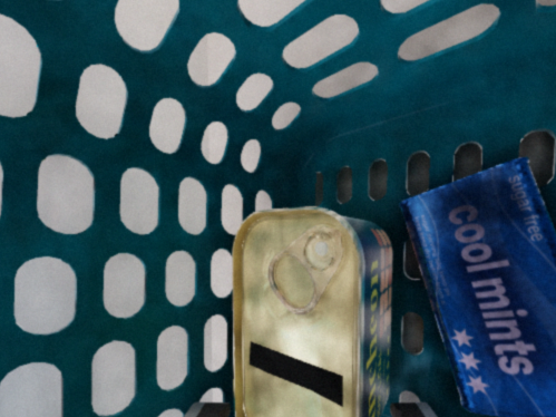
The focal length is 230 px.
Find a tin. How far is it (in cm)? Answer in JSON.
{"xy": [289, 403], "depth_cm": 8.4}
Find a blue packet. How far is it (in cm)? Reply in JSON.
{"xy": [505, 277], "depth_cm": 7.2}
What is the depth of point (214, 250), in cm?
10.2
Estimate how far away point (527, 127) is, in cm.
8.0
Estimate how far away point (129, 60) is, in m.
0.068
